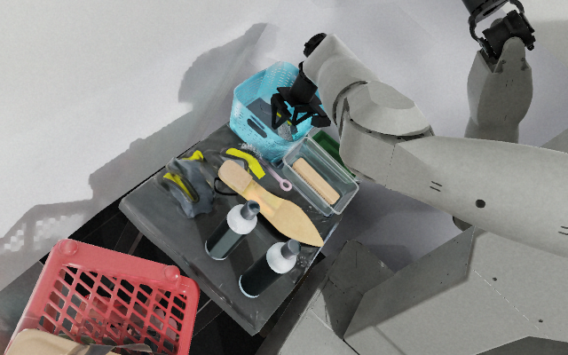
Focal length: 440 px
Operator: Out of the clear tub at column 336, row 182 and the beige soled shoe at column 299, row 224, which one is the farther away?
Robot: clear tub
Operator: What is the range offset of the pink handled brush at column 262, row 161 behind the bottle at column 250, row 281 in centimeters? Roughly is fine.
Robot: 24
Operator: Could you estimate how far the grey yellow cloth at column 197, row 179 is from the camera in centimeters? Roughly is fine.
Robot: 88
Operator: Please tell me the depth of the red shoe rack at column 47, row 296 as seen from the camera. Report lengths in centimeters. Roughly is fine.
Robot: 64
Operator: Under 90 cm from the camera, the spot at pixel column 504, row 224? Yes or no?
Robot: yes
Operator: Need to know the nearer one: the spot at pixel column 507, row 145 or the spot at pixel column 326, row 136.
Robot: spot at pixel column 507, row 145
